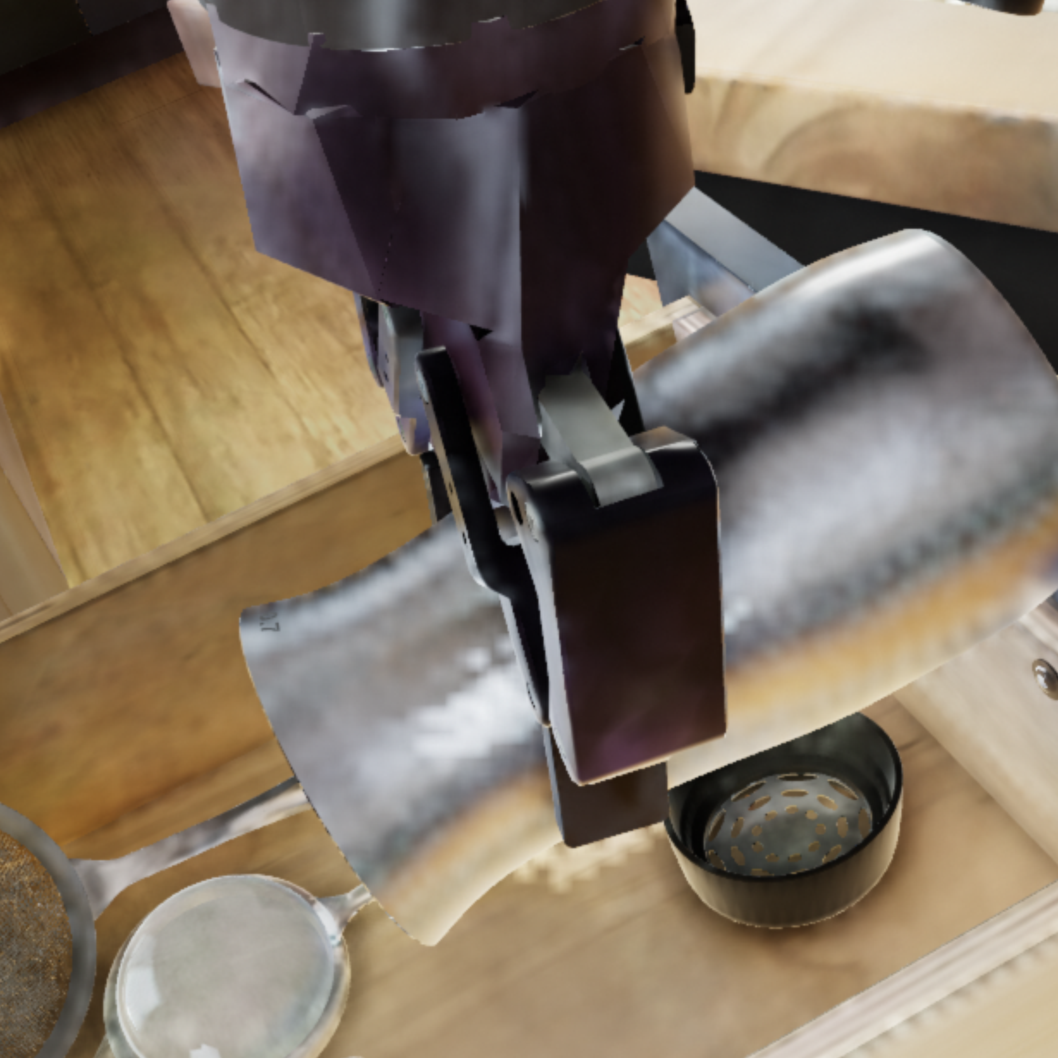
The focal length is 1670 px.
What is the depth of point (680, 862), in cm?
46.8
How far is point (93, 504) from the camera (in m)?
1.79
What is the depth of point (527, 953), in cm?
47.6
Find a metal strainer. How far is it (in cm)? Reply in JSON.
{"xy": [222, 1010], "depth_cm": 45.8}
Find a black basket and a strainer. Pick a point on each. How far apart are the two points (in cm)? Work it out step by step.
Black basket: pixel (873, 780), depth ≈ 48.0 cm
Strainer: pixel (83, 895), depth ≈ 49.8 cm
Gap across the image ≈ 23.4 cm
Depth gap = 49.8 − 48.0 = 1.8 cm
Distance = √(gap across the image² + depth gap²) = √(23.4² + 1.8²) = 23.5 cm
